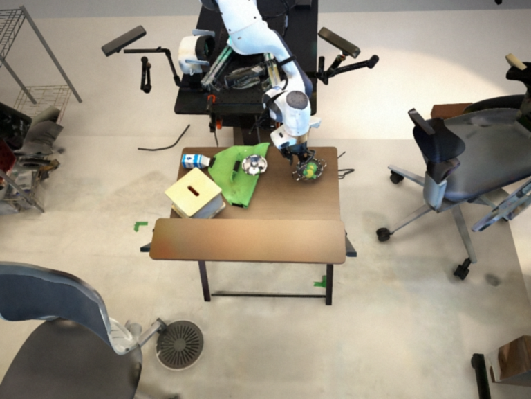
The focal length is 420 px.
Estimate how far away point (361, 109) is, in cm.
272.4
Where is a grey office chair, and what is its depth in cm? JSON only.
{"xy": [475, 163], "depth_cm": 179.9}
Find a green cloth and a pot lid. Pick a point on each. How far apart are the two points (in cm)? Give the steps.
Green cloth: at (229, 179), depth ≈ 163.3 cm
Pot lid: at (256, 161), depth ≈ 166.4 cm
Offset across the image ≈ 12.3 cm
Depth offset = 166.4 − 163.3 = 3.1 cm
Total distance = √(offset across the image² + depth offset²) = √(12.3² + 3.1²) = 12.7 cm
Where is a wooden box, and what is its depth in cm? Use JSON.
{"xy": [189, 208], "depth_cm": 145.8}
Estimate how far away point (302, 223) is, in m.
1.380
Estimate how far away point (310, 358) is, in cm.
195.0
